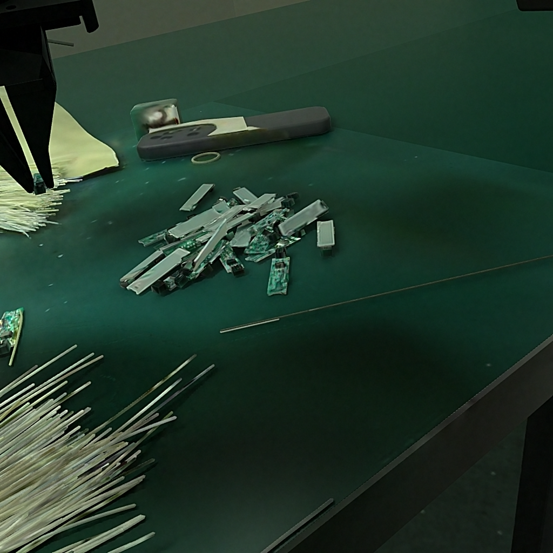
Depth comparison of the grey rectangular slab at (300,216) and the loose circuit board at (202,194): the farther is the loose circuit board.
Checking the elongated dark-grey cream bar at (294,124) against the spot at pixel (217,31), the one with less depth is the elongated dark-grey cream bar at (294,124).
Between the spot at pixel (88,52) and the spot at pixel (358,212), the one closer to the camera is the spot at pixel (358,212).
